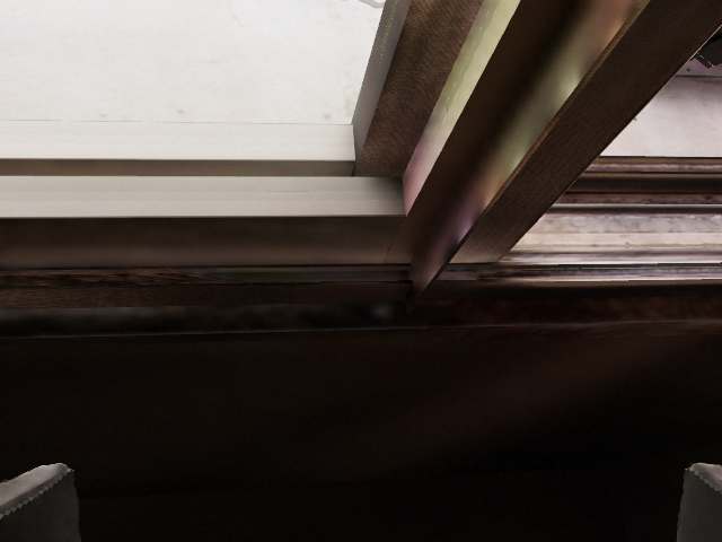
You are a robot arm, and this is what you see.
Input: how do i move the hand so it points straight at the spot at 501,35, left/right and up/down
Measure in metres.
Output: Right by 0.034m, up by 0.053m
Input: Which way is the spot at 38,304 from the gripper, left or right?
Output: Left
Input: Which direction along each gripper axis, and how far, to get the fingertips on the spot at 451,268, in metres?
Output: Right by 0.041m, down by 0.056m, forward by 0.261m
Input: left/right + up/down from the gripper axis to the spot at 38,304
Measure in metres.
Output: Left by 0.147m, down by 0.065m
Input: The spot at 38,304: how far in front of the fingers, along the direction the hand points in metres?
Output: 0.238m
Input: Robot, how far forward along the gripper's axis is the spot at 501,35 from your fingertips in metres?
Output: 0.125m
